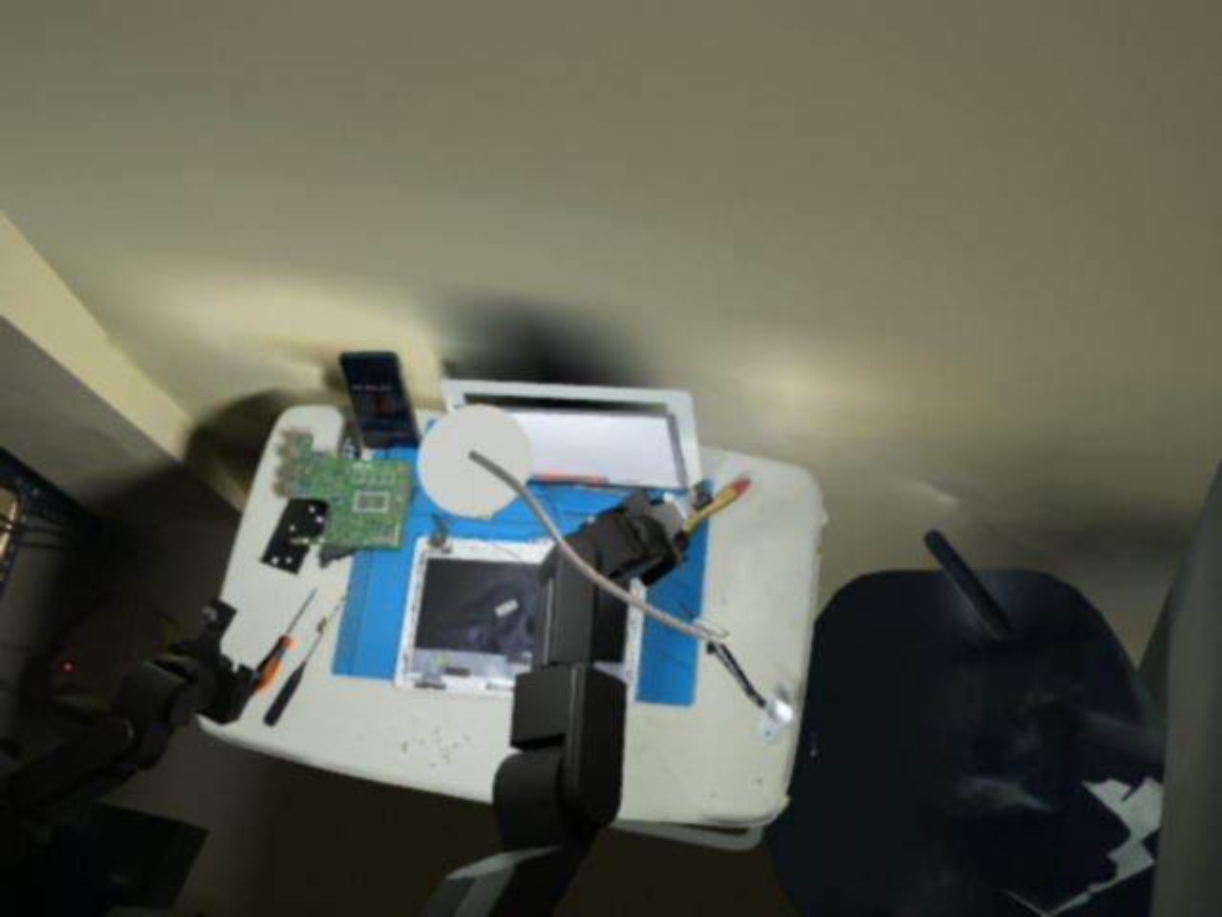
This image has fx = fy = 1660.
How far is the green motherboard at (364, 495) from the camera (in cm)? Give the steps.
Real size ≈ 17.2 cm
Opposite edges: (286, 487), (414, 501)
Size in pixels = sqrt((414 - 286)^2 + (501 - 487)^2) = 129 px
Depth = focal length * real size / size in pixels = 1660 * 17.2 / 129 = 221.3 cm
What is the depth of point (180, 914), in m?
1.46
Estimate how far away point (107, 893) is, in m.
2.68
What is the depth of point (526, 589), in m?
2.08
